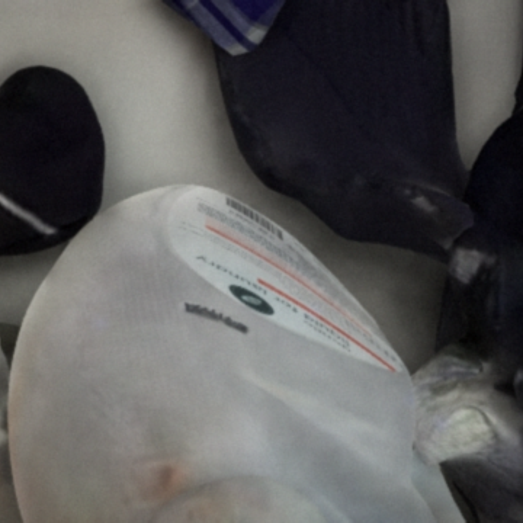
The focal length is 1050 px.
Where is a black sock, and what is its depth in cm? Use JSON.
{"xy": [12, 153], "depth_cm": 44.7}
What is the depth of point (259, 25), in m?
0.446
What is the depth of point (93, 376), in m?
0.303
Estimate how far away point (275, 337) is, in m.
0.324
